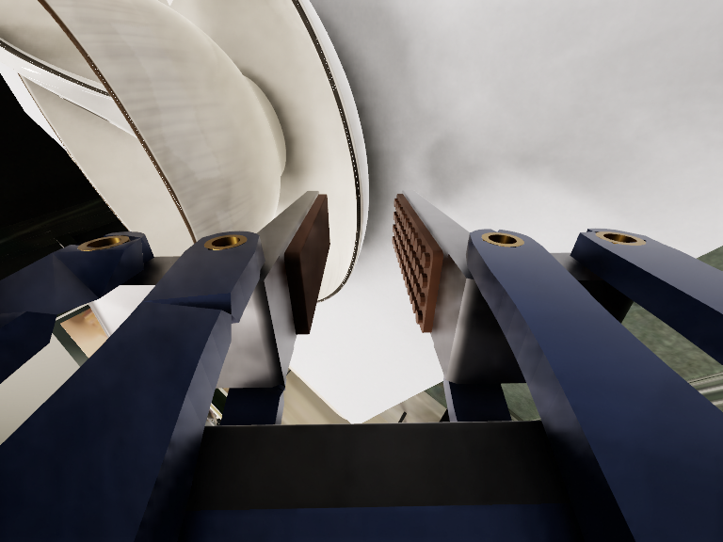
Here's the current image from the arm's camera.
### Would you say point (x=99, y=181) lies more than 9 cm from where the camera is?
Yes

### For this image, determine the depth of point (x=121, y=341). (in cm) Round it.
2

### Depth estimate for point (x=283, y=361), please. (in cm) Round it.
5

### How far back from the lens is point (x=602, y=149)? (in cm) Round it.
8

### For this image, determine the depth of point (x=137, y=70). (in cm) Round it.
7

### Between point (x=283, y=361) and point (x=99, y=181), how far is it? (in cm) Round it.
17

